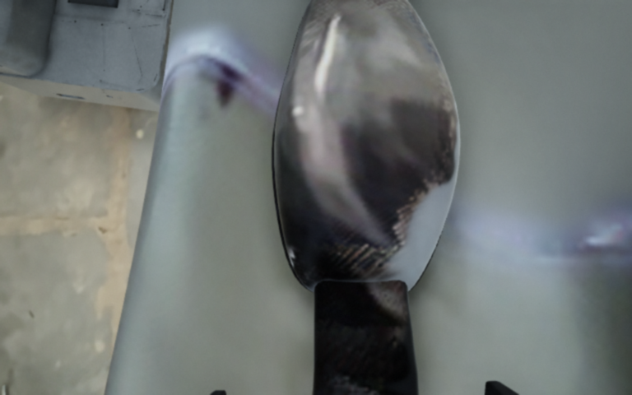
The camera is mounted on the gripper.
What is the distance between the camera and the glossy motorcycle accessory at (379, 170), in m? around 0.097 m
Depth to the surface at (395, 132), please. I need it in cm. around 9.6 cm
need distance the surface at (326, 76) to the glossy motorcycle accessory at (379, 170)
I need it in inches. around 1.1 in
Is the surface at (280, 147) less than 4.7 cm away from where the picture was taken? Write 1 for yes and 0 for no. 0
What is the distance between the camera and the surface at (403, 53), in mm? around 99 mm
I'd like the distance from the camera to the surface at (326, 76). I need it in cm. around 9.8 cm
